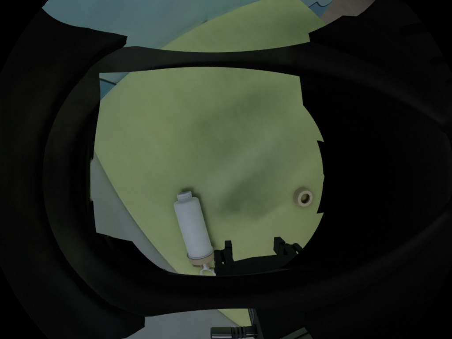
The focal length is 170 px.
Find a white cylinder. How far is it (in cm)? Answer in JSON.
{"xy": [190, 207], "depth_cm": 24.9}
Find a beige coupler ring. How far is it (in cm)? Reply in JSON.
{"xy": [298, 191], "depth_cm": 27.7}
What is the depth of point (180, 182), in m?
0.29
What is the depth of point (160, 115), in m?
0.28
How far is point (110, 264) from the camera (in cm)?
1.4
